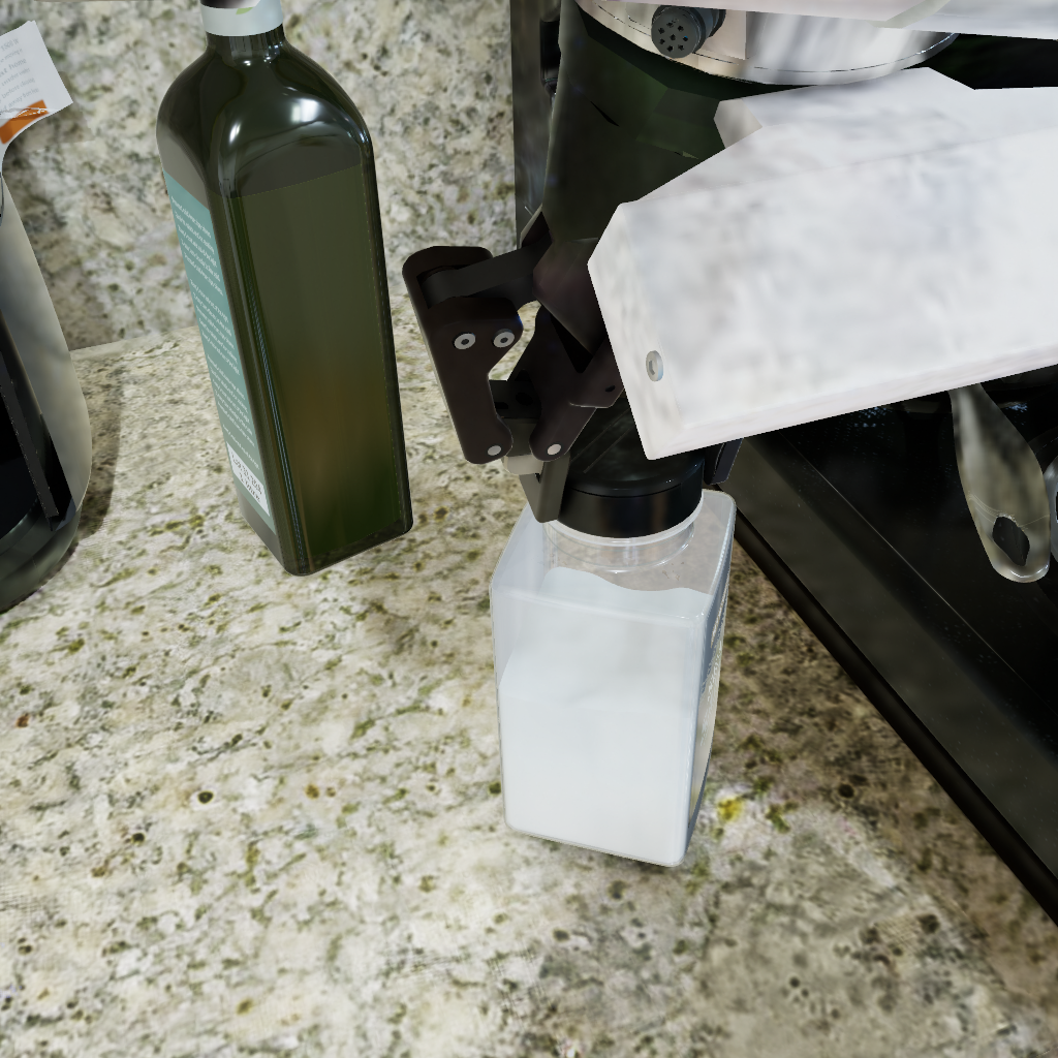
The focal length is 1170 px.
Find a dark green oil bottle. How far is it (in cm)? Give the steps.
Pixel: (327, 353)
Edge pixels: (193, 301), (385, 258)
Size in pixels = √((385 − 193)² + (301 − 258)²) = 197 px
Actual size ≈ 9.2 cm
Distance from the camera = focal length × actual size / size in pixels = 1170 × 9.2 / 197 = 54.6 cm
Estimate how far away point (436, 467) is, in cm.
65.1
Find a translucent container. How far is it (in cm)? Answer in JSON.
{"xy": [617, 666], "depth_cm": 38.4}
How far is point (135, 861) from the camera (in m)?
0.457
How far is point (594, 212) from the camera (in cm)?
25.7
